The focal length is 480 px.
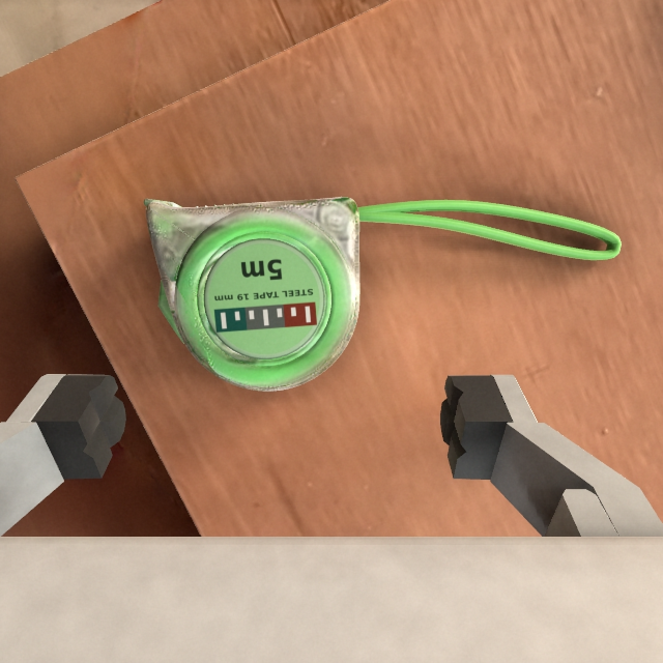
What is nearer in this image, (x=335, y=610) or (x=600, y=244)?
(x=335, y=610)

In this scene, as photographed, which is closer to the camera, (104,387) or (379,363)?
(104,387)

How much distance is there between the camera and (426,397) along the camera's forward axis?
0.194 metres

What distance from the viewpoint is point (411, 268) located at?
18.8 cm

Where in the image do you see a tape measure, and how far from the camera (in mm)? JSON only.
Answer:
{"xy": [276, 303], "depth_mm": 157}

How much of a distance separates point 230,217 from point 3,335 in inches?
5.89

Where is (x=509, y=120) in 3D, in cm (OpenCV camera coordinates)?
(6.7, -8.0, 18.3)

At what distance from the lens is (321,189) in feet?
0.605

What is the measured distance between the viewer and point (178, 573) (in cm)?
6.1

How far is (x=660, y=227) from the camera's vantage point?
18.8cm

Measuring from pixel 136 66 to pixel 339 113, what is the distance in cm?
10.5

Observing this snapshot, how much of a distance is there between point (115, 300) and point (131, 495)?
0.108 meters

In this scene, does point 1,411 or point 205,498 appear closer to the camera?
point 205,498

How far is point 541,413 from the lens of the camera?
196 millimetres

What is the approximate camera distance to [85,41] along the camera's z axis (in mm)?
216

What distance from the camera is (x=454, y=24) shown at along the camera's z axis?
0.179 meters

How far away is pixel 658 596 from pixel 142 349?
0.176m

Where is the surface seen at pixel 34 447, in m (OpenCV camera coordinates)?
(-0.060, 0.023, 0.097)
